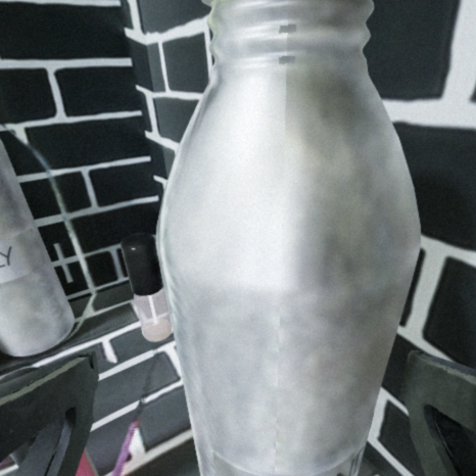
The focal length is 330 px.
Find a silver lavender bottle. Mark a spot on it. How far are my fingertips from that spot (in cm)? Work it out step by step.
Where the fingertips would meet: at (248, 372), depth ≈ 8.8 cm
Silver lavender bottle: at (303, 351), depth ≈ 6.2 cm
Forward = object depth − fingertip depth = 6.2 − 8.8 = -2.6 cm
Right of the fingertips ≈ 0.9 cm
Down from the fingertips ≈ -1.3 cm
Straight-line distance = √(forward² + right² + down²) = √((-2.6)² + 0.9² + (-1.3)²) = 3.0 cm
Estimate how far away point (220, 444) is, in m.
0.088
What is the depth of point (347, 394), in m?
0.072
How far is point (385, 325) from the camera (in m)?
0.067
